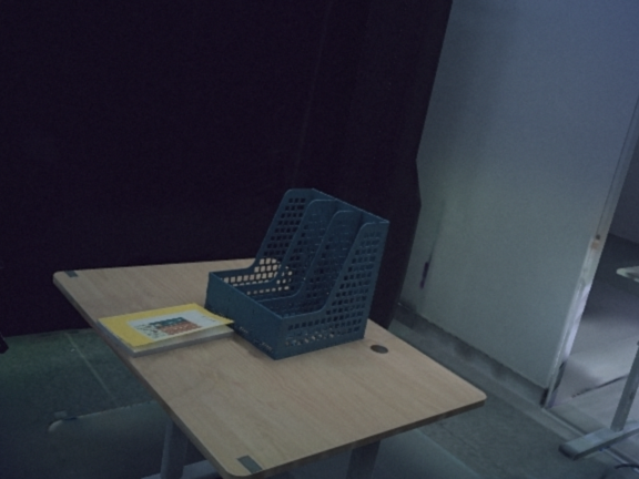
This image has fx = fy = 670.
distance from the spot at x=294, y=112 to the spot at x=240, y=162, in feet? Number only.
1.1
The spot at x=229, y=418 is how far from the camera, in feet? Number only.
3.6
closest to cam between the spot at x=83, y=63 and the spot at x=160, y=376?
spot at x=160, y=376
